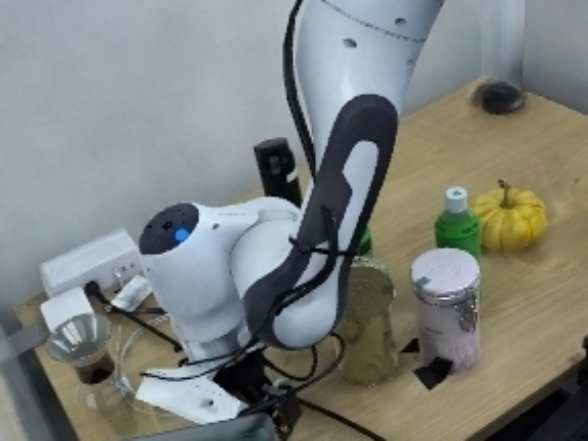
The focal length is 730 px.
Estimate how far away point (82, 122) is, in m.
1.36
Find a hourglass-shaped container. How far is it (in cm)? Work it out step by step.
Position in the image: (85, 345)
Edge pixels: (61, 354), (106, 332)
Apparent size = √((106 − 61)² + (354 − 332)²) = 50 px
Real size ≈ 6.0 cm
Depth = focal length × real size ÷ apparent size = 730 × 6.0 ÷ 50 = 87.6 cm
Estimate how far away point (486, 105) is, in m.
1.59
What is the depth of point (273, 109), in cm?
156.9
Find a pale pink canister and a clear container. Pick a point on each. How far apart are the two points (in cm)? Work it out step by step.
Pale pink canister: pixel (449, 333), depth ≈ 100.9 cm
Clear container: pixel (109, 421), depth ≈ 92.7 cm
Difference in the image plane ≈ 45.9 cm
Depth difference = 100.9 − 92.7 = 8.2 cm
Distance = √(difference in the image plane² + depth difference²) = √(45.9² + 8.2²) = 46.6 cm
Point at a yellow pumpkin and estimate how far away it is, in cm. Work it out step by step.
Position in the image: (511, 210)
Edge pixels: (499, 180), (518, 247)
Apparent size = √((518 − 499)² + (247 − 180)²) = 70 px
Real size ≈ 11.7 cm
Depth = focal length × real size ÷ apparent size = 730 × 11.7 ÷ 70 = 122.0 cm
